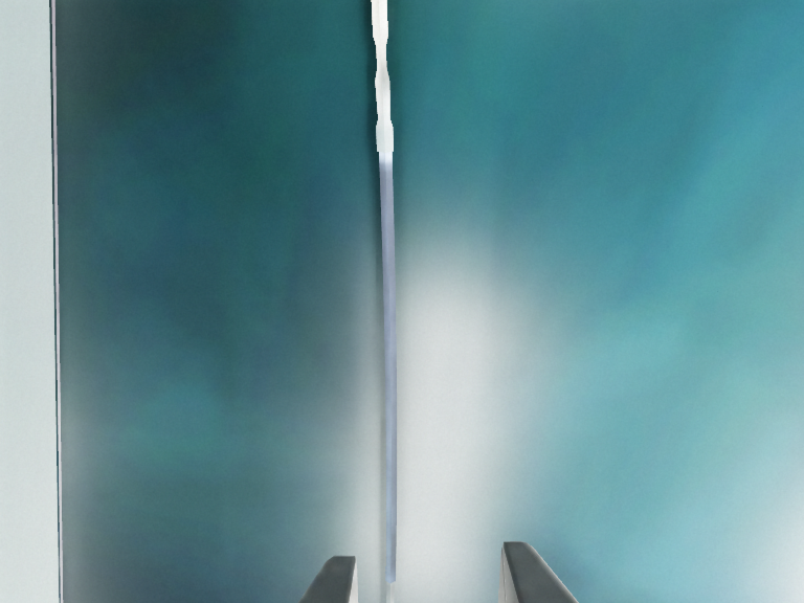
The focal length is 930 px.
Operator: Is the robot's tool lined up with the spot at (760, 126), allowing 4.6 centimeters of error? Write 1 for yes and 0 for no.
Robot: 0
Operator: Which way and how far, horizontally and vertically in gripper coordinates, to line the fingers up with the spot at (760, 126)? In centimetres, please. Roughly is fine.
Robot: Right: 4 centimeters, up: 5 centimeters
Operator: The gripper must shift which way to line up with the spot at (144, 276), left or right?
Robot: Left
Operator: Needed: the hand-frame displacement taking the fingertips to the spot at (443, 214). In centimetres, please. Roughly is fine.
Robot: Right: 0 centimeters, up: 4 centimeters, forward: 2 centimeters
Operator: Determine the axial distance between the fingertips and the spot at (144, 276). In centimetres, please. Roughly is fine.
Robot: 2 centimeters
